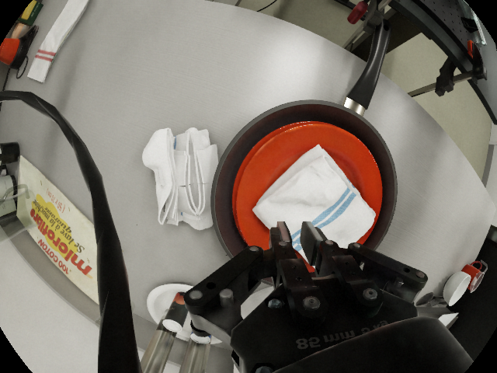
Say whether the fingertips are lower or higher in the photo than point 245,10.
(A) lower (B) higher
(A) lower

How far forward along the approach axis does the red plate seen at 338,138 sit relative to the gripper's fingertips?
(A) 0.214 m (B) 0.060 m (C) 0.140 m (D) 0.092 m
(C) 0.140 m

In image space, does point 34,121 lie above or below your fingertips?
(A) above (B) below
(A) above

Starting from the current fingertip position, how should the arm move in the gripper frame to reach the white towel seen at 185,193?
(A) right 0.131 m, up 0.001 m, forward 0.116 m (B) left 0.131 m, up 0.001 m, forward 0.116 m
(B) left 0.131 m, up 0.001 m, forward 0.116 m

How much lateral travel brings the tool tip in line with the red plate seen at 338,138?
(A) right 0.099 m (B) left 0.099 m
(A) right 0.099 m

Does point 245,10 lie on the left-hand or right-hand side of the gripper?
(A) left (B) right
(A) left

